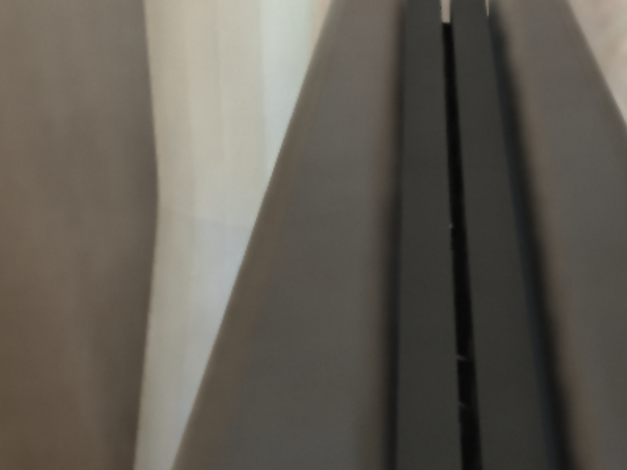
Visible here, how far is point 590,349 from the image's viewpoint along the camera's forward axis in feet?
0.154

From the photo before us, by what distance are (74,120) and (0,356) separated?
2.9 cm

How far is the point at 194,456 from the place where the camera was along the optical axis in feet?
0.141

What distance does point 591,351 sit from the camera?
47 millimetres

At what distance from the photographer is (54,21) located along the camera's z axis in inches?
6.42

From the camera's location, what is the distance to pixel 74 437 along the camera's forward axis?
0.559 ft

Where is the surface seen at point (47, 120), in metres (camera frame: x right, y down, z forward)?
(-0.030, -0.013, 0.165)

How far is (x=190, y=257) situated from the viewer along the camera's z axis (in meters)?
0.121

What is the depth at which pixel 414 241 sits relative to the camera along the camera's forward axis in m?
0.056

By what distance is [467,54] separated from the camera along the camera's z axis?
2.93 inches

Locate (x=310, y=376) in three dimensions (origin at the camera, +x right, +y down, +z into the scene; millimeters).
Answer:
(0, 5, 46)

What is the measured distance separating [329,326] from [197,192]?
72 mm

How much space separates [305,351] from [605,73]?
0.067m

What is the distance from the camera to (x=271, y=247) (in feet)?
0.177

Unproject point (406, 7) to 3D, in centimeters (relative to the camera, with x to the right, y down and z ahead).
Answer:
(0.5, -1.3, 8.3)

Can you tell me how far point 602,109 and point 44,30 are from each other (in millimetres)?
109
